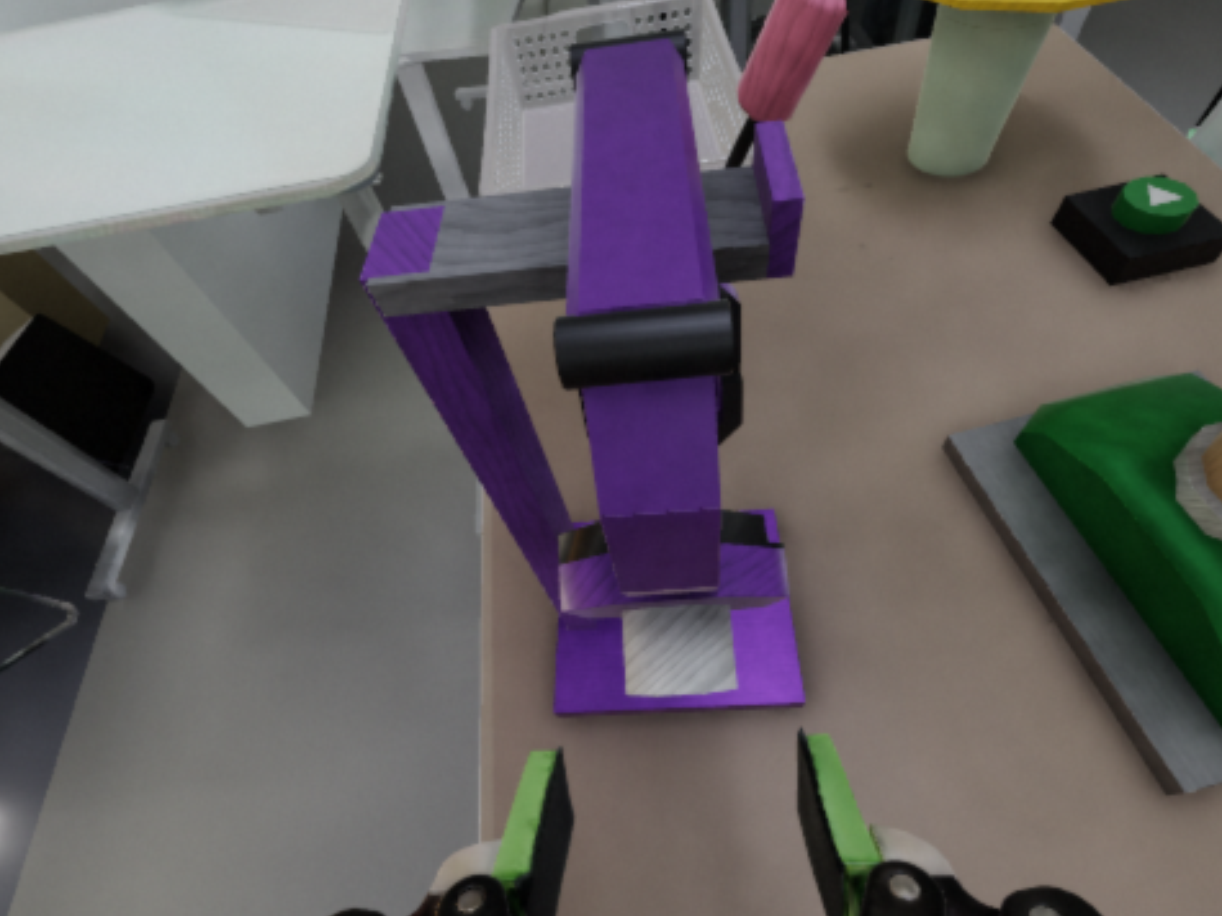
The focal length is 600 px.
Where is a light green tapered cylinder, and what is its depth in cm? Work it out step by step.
Pixel: (984, 65)
Endpoints: (923, 79), (1015, 98)
Apparent span = √((1015 - 923)² + (98 - 79)²) = 94 px
True span ≈ 6.9 cm
Distance = focal length × true span / apparent span = 600 × 6.9 / 94 = 44.0 cm
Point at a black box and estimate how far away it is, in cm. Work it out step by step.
Pixel: (1176, 232)
Endpoints: (1132, 180), (1154, 274)
Apparent span = √((1154 - 1132)² + (274 - 180)²) = 97 px
True span ≈ 6.9 cm
Distance = focal length × true span / apparent span = 600 × 6.9 / 97 = 42.7 cm
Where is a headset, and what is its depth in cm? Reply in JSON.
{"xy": [652, 389], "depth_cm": 9.9}
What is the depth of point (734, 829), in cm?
27.8
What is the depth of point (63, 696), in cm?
132.1
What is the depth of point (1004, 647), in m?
0.307
